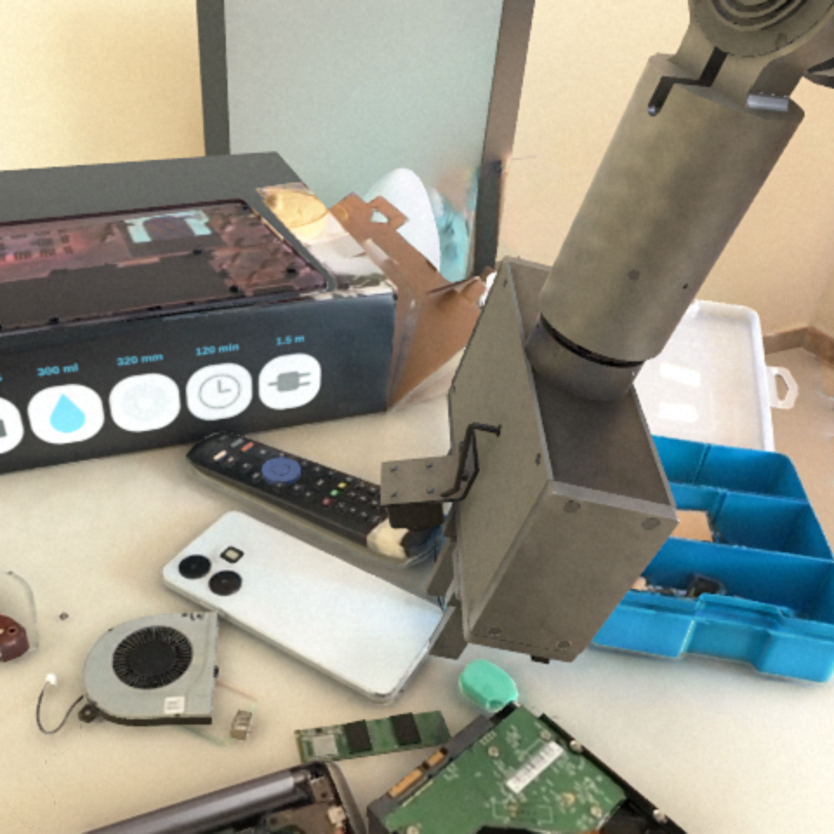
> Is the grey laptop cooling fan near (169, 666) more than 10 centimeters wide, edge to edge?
No
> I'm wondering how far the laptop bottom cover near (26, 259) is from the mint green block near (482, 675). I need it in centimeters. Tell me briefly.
Best guess: 42.6 centimeters.
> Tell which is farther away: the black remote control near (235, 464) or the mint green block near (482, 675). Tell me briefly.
The black remote control is the more distant one.
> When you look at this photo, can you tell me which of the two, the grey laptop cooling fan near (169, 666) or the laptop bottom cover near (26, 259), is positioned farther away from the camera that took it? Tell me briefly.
I think the laptop bottom cover.
